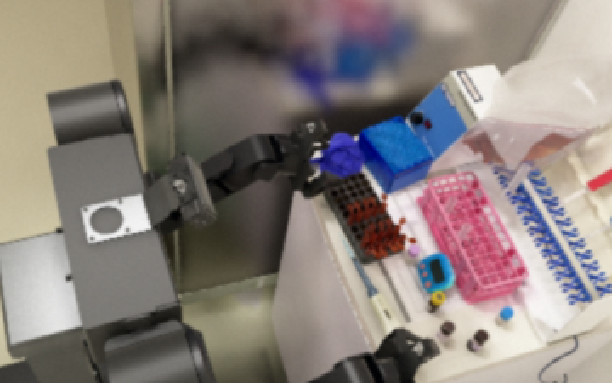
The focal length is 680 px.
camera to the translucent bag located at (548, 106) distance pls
1.27 m

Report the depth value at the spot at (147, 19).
1.10 m

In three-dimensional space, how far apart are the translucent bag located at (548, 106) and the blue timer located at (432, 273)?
0.38 m

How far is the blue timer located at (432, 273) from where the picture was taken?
1.28 m

